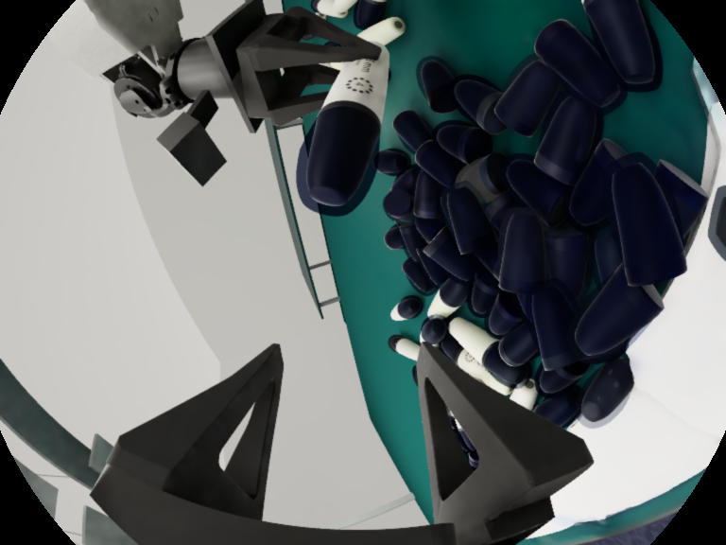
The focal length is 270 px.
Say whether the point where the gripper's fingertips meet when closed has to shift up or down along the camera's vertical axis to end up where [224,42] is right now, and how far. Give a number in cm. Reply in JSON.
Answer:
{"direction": "up", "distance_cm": 18.0}

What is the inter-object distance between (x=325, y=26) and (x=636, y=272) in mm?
231

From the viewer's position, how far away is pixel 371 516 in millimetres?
1260

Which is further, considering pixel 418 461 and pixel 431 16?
pixel 418 461

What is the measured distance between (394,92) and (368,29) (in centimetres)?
10.1

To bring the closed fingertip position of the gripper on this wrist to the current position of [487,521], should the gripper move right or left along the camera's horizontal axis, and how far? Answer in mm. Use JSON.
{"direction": "right", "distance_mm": 35}

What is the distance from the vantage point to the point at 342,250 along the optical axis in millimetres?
949

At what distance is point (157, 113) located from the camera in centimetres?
15.9

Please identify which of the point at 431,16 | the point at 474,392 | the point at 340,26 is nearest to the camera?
the point at 474,392

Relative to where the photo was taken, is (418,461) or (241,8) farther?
(418,461)

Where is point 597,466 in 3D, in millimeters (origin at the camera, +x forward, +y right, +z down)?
(145, 229, 189)

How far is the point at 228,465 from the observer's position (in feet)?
0.240

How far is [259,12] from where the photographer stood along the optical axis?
12.5 centimetres

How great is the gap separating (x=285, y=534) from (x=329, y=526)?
1998 mm

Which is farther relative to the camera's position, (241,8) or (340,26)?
(340,26)

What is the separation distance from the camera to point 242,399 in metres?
0.067

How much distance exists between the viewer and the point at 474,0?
14.2 cm

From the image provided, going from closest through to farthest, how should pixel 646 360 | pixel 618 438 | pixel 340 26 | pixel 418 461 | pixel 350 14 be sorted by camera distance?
pixel 646 360
pixel 618 438
pixel 350 14
pixel 340 26
pixel 418 461

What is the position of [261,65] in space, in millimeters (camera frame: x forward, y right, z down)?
(127, -63, -128)

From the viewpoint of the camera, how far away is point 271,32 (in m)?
0.120

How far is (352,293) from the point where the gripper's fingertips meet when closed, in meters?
0.925

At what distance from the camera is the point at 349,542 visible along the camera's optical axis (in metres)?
0.027

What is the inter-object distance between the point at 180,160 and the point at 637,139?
10.90 inches

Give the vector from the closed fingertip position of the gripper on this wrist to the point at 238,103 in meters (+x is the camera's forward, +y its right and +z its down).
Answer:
(0.053, -0.088, -0.162)

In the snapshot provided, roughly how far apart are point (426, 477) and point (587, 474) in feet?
3.086

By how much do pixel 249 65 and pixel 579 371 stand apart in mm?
328

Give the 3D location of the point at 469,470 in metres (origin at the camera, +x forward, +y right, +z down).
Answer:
(0.074, 0.038, 0.071)
